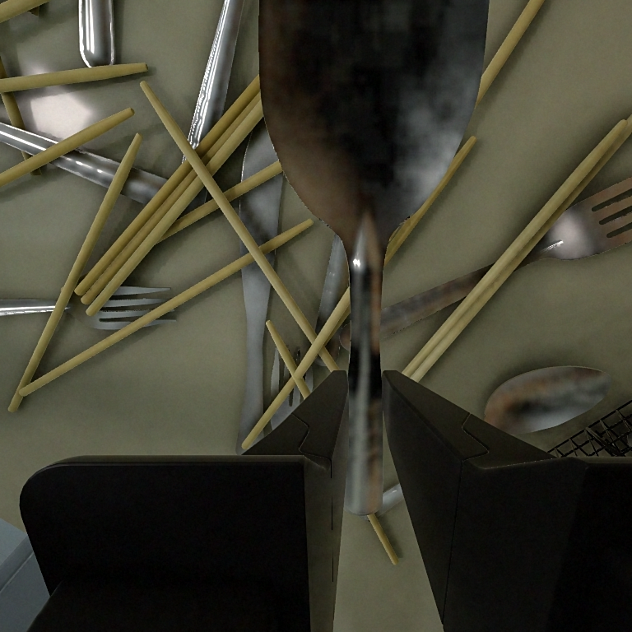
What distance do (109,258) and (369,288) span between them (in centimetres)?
15.2

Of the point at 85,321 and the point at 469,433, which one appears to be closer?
the point at 469,433

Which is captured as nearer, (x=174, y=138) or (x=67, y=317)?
(x=174, y=138)

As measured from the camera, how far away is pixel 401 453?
0.085 metres

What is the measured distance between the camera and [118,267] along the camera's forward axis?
18.4cm

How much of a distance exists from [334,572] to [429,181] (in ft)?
0.268

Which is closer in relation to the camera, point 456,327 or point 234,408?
point 456,327

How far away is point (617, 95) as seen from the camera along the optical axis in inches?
5.84

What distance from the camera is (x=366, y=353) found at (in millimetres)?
96

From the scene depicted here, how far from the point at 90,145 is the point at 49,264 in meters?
0.072

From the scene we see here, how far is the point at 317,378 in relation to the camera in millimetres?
212

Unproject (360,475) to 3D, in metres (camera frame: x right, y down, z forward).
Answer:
(0.015, 0.055, 0.123)

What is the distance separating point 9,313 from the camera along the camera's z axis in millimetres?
207

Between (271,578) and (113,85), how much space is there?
0.672ft

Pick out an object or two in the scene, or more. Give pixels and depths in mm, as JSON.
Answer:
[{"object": "wooden chopstick", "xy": [34, 81], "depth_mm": 158}, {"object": "silver spoon", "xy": [521, 413], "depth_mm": 206}]

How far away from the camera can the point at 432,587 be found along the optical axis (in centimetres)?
7.0

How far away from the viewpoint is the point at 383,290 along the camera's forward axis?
0.188 metres

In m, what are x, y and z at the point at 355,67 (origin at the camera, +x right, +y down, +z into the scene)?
(0.008, -0.049, 0.070)
